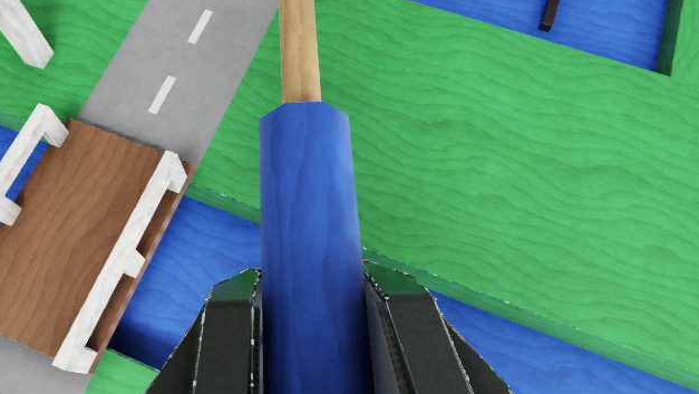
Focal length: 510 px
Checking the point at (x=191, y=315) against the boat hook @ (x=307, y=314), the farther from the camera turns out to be the point at (x=191, y=315).
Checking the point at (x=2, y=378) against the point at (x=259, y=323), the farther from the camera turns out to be the point at (x=2, y=378).
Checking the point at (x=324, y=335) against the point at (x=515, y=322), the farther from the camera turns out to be the point at (x=515, y=322).
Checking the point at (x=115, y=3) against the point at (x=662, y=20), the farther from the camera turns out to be the point at (x=662, y=20).
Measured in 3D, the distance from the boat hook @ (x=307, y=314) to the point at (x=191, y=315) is 14 centimetres.
